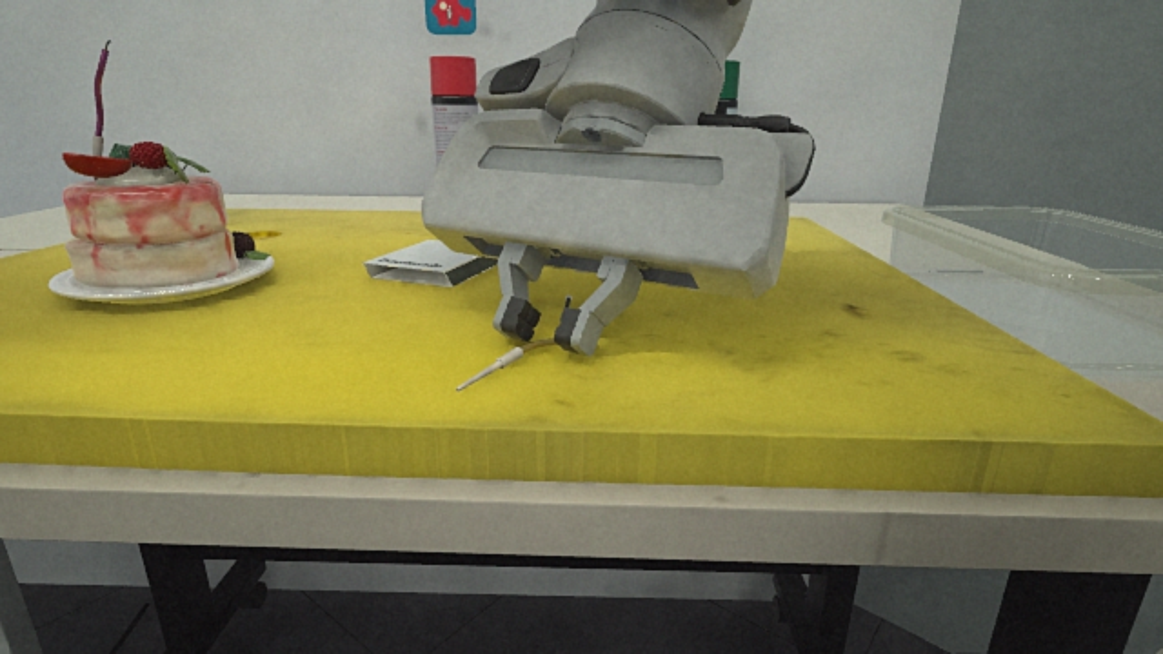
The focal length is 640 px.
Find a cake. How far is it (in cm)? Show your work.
Location: (131, 251)
Opposite edges: (161, 143), (161, 303)
Size in the image = 303 - 143 = 160 px
Real size ≈ 9.9 cm
Depth = focal length × real size / size in the image = 640 × 9.9 / 160 = 39.6 cm
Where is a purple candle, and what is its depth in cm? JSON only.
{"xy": [99, 135], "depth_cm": 39.8}
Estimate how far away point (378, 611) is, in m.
1.215
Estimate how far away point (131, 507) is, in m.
0.246
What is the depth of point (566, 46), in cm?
33.6
